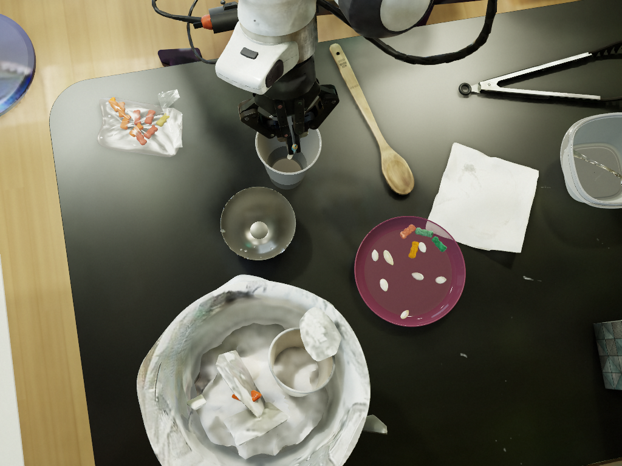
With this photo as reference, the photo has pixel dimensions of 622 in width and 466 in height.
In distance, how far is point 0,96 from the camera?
1.897 m

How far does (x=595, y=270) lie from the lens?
1.201 m

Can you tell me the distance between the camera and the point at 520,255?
1.200 metres

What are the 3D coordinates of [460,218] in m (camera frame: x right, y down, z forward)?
(0.258, -0.026, 1.204)

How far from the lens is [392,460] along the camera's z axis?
1125 millimetres

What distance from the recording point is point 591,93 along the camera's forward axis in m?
1.263

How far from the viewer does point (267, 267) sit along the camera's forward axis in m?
1.174

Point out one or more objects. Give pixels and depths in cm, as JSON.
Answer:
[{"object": "purple plate", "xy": [431, 304], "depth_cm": 117.3}, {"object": "cup", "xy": [329, 366], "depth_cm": 92.3}, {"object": "white napkin", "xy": [487, 216], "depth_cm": 120.8}, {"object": "wooden spoon", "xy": [390, 165], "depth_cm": 120.9}, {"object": "silver metal bowl", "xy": [248, 215], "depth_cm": 118.1}, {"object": "clear candy packet", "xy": [121, 133], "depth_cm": 118.6}]

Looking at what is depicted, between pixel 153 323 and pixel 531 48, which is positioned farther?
pixel 531 48

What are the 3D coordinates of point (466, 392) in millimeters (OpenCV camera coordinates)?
(257, 263, 1151)

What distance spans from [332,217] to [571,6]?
60.1 cm

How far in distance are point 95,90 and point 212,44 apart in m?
0.831

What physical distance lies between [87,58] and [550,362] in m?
1.480

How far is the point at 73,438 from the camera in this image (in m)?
1.772

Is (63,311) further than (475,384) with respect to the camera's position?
Yes

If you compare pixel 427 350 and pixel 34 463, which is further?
pixel 34 463

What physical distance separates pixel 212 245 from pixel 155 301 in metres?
0.131

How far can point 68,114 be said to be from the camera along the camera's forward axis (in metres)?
1.207
